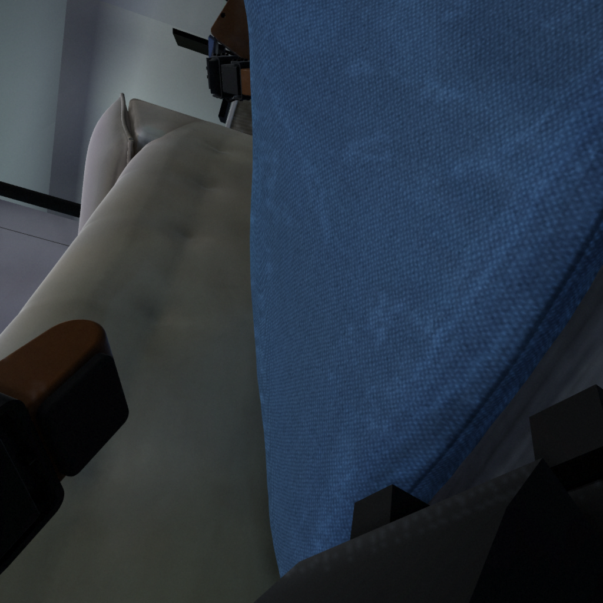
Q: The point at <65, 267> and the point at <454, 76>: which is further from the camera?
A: the point at <65, 267>
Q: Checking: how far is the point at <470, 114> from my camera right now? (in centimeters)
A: approx. 24.1 centimeters
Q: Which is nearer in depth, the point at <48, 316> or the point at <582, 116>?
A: the point at <582, 116>
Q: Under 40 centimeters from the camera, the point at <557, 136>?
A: yes
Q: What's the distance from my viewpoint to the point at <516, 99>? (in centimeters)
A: approx. 22.1 centimeters
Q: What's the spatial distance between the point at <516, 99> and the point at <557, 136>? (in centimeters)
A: approx. 2.5 centimeters
